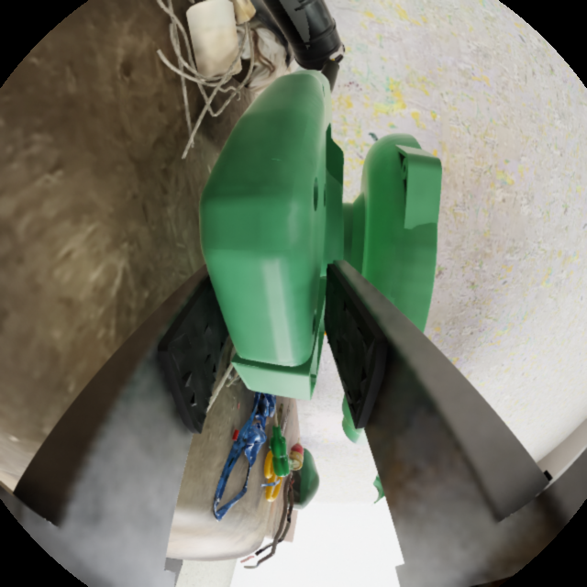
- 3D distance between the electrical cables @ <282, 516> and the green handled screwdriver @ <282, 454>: 0.229 m
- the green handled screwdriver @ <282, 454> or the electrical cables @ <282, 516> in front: The green handled screwdriver
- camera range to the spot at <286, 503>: 0.354 m
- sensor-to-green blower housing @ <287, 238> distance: 0.048 m
